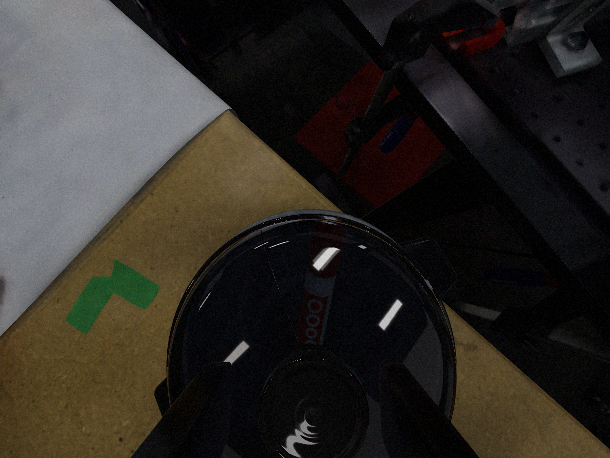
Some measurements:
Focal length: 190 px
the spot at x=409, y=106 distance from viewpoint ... 0.211 m.
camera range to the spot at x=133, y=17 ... 1.063 m.
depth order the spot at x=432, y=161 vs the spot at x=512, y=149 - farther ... The spot at x=432, y=161.
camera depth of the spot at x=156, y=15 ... 0.752 m.
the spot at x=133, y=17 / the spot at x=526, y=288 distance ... 2.442 m.
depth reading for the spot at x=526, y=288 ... 0.852 m.
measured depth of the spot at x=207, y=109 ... 0.171 m.
